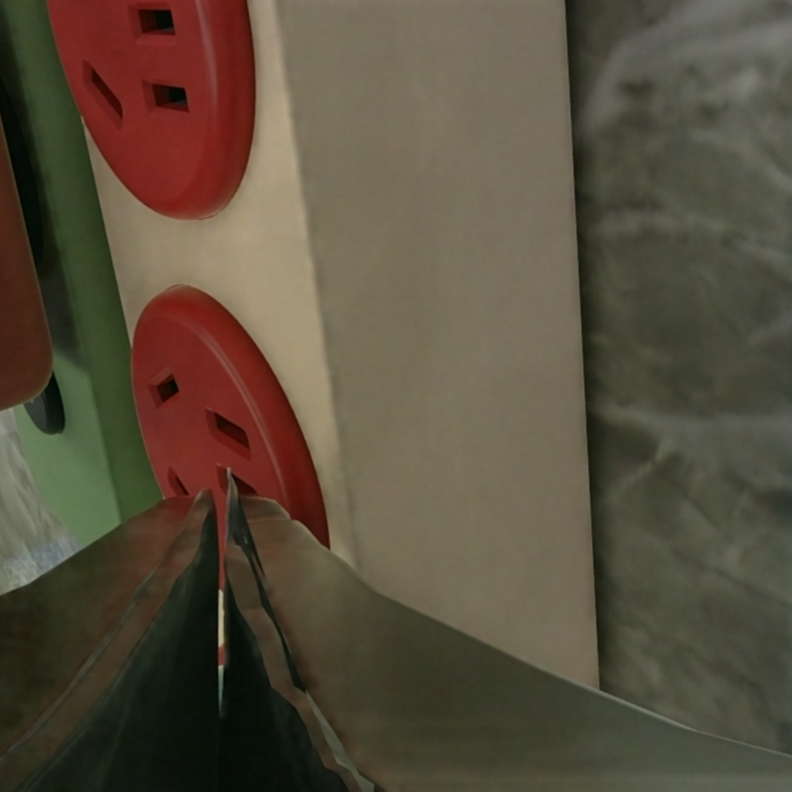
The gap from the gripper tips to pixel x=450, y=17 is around 1.5 in.
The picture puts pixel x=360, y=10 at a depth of 3.6 in.
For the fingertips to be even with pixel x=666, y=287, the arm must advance 0.5 in.
